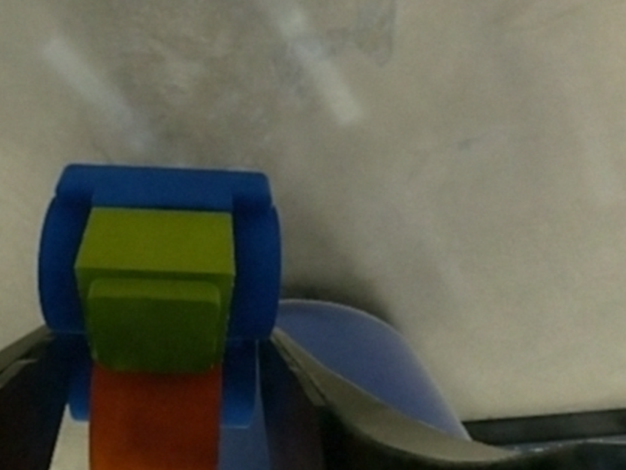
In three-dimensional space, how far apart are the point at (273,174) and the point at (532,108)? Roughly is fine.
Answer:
Roughly 0.13 m.
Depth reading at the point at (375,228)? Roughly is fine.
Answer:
Somewhere near 0.28 m.
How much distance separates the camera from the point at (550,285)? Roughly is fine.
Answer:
The camera is 0.35 m from the point at (550,285).
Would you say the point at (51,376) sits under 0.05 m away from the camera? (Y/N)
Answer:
N
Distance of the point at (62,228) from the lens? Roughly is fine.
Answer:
Approximately 0.09 m.
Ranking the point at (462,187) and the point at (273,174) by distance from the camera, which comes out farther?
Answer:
The point at (462,187), by depth.
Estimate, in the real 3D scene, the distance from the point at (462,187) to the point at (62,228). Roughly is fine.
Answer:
About 0.23 m.
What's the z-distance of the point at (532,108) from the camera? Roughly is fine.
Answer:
Around 0.26 m.
